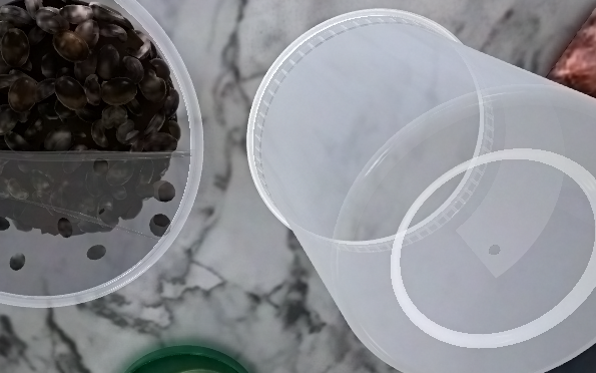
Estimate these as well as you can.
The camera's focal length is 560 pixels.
Q: Taking depth into account, what's the distance between the clear cup at column 531, row 188 and pixel column 202, row 188? A rough figure will do.
A: Approximately 7 in.
Q: From the camera, how far is pixel column 102, row 351? A rough figure will do.
A: Estimated at 12 in.
Q: Depth to pixel column 49, row 34, please. A rough figure will do.
A: Looks like 7 in.
